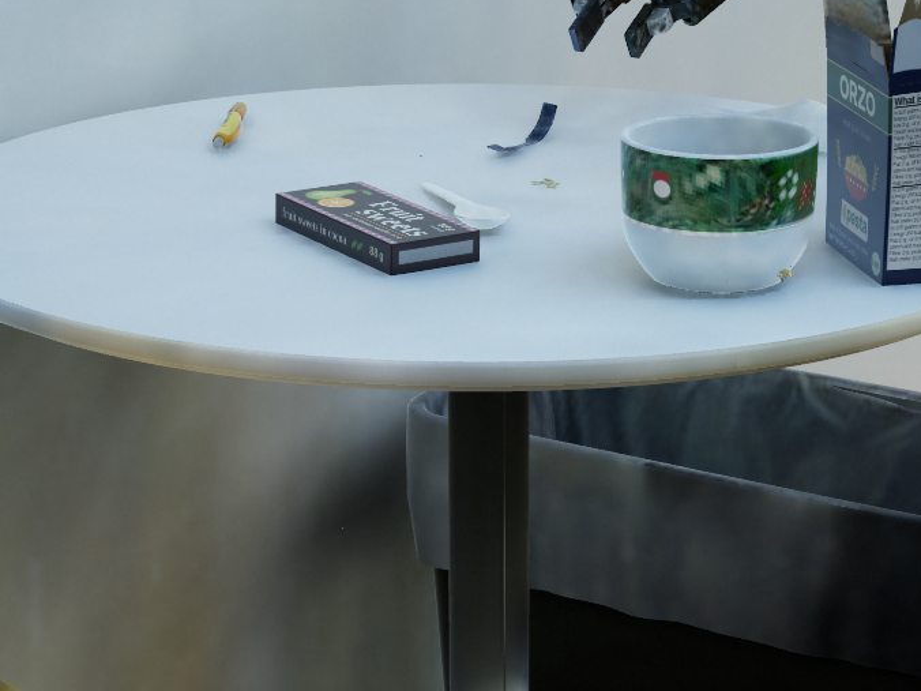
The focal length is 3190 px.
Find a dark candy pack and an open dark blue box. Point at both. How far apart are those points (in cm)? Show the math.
Dark candy pack: at (318, 216), depth ~ 202.2 cm
Open dark blue box: at (880, 89), depth ~ 191.4 cm
Gap in the image plane ~ 35.4 cm
Depth gap = 202.2 - 191.4 = 10.8 cm
Distance = sqrt(gap in the image plane**2 + depth gap**2) = sqrt(35.4**2 + 10.8**2) = 37.0 cm
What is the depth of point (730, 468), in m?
2.81
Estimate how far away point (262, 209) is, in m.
2.11
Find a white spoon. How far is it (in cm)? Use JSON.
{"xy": [476, 216], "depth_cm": 207.9}
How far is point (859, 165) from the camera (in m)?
1.96
